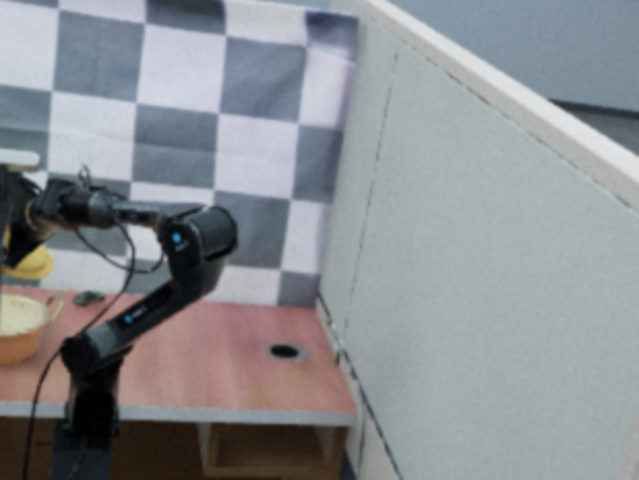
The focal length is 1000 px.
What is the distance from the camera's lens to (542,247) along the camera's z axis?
1092 millimetres

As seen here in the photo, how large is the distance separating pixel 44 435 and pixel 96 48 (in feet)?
2.539

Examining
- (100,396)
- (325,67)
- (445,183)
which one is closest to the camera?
(445,183)

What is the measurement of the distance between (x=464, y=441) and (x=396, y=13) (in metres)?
0.879

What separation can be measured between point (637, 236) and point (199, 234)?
0.647m

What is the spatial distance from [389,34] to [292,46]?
0.866ft

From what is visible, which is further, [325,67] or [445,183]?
[325,67]

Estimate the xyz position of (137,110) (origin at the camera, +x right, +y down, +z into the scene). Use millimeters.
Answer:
(-344, -247, 1990)

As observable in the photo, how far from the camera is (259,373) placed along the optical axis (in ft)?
6.043

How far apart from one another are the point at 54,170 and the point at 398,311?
80.1 cm

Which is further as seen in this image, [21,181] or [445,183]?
[21,181]

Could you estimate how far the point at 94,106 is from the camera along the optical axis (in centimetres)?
198.9

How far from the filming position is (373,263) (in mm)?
1748

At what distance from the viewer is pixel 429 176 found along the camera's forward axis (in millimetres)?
1495

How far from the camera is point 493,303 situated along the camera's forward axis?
1215mm

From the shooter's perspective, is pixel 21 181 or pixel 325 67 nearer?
pixel 21 181

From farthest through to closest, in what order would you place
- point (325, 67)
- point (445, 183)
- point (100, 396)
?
point (325, 67), point (100, 396), point (445, 183)

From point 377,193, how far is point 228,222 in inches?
16.32

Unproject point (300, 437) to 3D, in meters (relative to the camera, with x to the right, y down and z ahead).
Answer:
(-0.034, 0.377, 1.920)

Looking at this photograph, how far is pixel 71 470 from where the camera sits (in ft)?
4.954

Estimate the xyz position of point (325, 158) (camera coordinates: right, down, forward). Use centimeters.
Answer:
(1.5, -16.6, 205.6)

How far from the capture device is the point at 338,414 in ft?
5.730

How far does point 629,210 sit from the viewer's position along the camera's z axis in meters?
0.917
